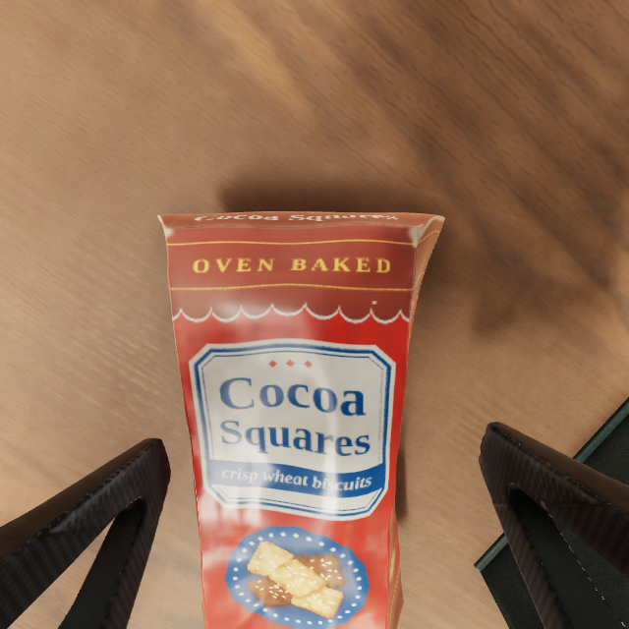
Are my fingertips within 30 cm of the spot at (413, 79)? yes
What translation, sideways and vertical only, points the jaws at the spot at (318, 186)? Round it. left by 0 cm, up by 7 cm
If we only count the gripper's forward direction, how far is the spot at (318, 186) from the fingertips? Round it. around 5 cm
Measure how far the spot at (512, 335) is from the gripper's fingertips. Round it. around 9 cm
